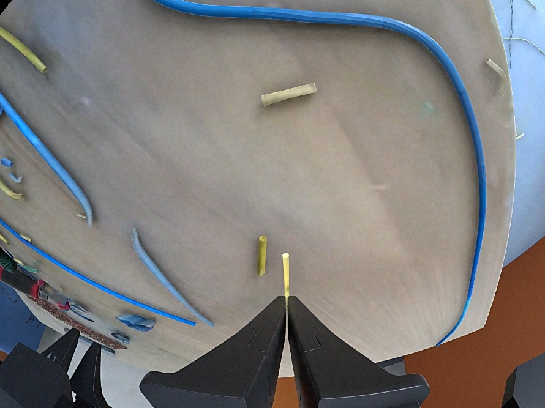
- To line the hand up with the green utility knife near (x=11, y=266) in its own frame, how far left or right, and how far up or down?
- 32.5 centimeters left, 2.1 centimeters down
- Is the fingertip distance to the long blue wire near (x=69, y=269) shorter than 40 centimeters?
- yes
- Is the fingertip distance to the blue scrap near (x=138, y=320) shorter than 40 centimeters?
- yes
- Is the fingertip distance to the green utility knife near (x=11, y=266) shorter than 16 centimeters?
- no
